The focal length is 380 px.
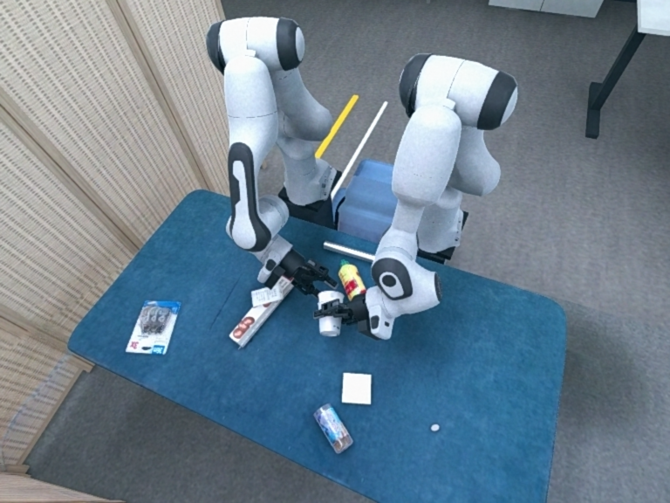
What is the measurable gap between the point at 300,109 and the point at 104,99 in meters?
0.873

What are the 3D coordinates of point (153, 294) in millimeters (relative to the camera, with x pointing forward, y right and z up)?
(1274, -602, -143)

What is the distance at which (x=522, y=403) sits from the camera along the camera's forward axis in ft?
3.370

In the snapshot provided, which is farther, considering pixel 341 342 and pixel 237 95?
pixel 341 342

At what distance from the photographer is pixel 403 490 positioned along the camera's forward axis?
0.936 meters

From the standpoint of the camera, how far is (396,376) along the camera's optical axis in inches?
42.70

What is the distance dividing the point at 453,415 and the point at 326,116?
35.50 inches

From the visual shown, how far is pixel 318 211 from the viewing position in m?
1.472

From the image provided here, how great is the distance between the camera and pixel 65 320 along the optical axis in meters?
1.689

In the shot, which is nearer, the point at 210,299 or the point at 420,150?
the point at 420,150

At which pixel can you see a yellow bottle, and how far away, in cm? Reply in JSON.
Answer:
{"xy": [358, 285], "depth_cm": 118.0}

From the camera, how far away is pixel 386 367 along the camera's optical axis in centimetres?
110.1

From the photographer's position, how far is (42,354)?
163.9 centimetres

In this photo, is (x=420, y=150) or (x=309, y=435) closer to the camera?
(x=420, y=150)

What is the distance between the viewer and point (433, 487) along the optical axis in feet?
3.070

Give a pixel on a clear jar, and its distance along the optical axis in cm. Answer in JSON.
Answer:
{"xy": [336, 440], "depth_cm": 95.9}

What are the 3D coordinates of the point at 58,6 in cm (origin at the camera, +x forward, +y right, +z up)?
(121.1, -87.2, 77.0)

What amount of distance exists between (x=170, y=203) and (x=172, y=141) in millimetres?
320

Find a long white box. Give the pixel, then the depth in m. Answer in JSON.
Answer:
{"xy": [244, 336], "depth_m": 1.139}

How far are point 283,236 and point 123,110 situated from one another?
0.848m
